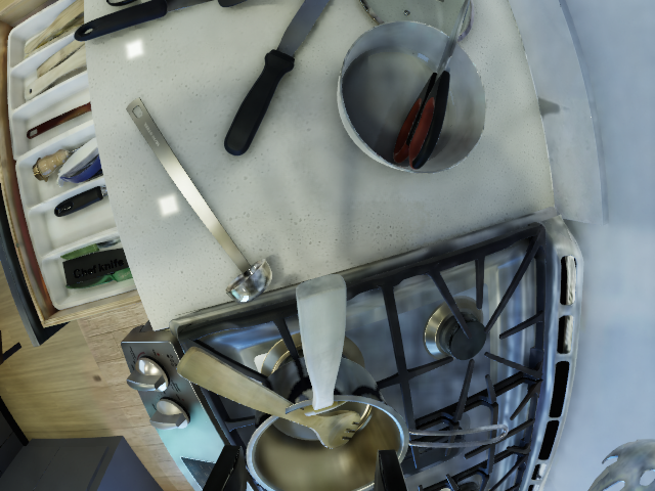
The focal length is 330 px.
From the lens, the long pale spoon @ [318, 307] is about five inches away.
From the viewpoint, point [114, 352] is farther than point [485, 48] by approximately thirty-five inches.
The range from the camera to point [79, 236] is nineteen inches.
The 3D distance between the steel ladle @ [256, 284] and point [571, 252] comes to seventeen inches.
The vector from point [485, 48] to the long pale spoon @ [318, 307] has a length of eighteen inches.
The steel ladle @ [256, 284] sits thirteen inches from the camera.
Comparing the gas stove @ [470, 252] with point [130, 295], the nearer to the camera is the gas stove @ [470, 252].
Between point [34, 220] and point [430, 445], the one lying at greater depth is point [34, 220].
